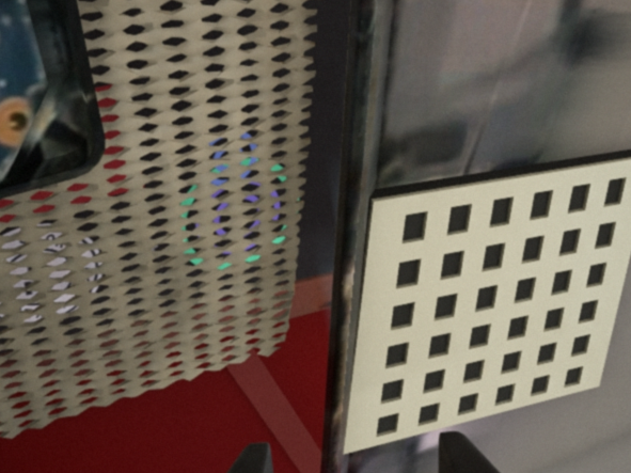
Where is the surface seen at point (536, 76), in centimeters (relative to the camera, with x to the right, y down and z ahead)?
(4.8, -3.5, 17.8)

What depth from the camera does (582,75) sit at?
0.605ft

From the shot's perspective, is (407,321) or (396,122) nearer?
(396,122)

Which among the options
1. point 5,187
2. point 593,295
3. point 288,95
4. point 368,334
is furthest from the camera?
point 593,295

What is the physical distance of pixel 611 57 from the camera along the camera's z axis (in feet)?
0.61

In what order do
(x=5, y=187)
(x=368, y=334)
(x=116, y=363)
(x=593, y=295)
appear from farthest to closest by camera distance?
(x=593, y=295)
(x=368, y=334)
(x=116, y=363)
(x=5, y=187)

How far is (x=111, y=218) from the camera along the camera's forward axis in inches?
5.94

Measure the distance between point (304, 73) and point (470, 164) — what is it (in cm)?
5.2

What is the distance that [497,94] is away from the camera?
0.18 metres

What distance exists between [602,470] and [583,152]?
0.15 meters

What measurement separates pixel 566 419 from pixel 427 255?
0.12m

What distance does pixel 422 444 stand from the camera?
0.24 m

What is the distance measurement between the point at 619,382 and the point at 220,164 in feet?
0.61

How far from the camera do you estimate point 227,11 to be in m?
0.14

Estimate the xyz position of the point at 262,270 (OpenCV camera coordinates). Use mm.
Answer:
(-12, 7, 176)

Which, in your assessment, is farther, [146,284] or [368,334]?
[368,334]

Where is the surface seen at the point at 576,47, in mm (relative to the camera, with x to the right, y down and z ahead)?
(57, -42, 179)

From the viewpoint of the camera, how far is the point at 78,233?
150 millimetres

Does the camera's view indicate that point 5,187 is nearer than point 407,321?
Yes

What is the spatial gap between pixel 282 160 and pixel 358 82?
2.8 cm

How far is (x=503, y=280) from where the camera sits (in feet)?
0.68

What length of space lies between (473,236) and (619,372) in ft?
0.38

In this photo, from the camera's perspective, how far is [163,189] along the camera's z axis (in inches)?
6.00
